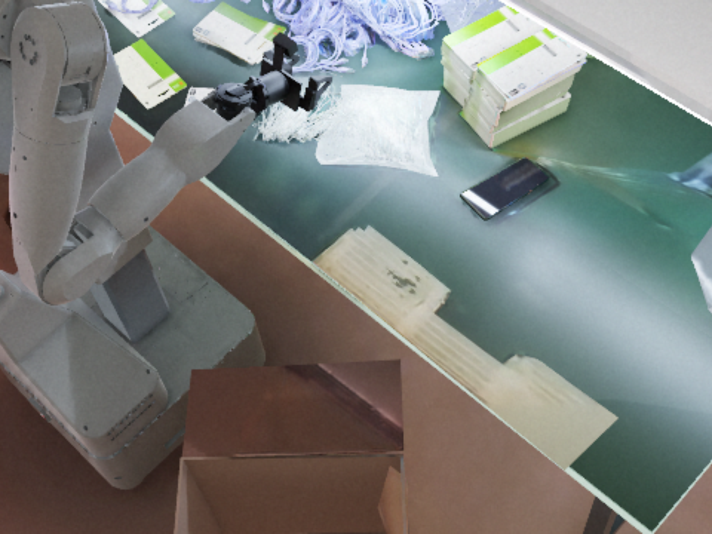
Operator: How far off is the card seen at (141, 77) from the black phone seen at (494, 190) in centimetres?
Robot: ~81 cm
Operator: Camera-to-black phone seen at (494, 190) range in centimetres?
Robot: Its depth is about 212 cm.
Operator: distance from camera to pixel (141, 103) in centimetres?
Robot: Estimated at 231 cm.
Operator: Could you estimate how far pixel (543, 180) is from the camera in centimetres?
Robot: Somewhere near 212 cm.
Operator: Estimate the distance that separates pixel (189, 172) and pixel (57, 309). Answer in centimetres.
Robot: It comes to 56 cm.
